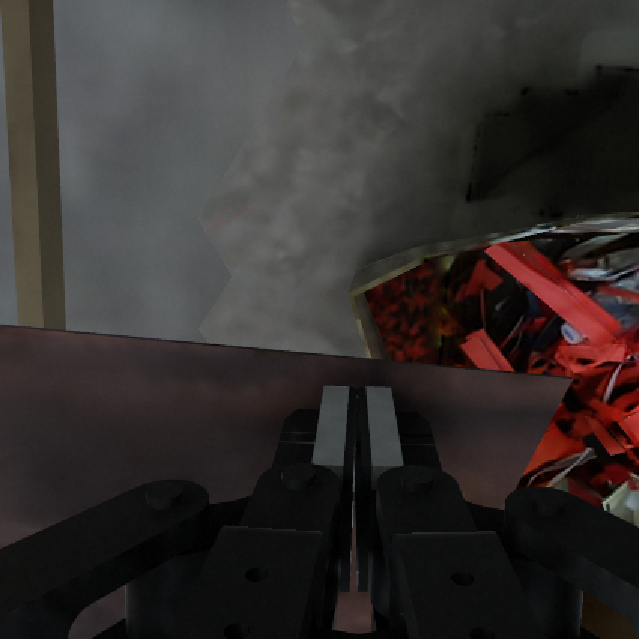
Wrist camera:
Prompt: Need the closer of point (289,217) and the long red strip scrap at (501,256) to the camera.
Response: the long red strip scrap at (501,256)

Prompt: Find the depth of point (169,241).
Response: 103.8 centimetres

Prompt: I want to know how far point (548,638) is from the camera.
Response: 10.8 centimetres

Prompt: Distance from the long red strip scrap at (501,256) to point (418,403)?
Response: 74.0 centimetres

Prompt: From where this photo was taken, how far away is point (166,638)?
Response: 11.0 centimetres

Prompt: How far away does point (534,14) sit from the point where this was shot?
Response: 90.9 centimetres

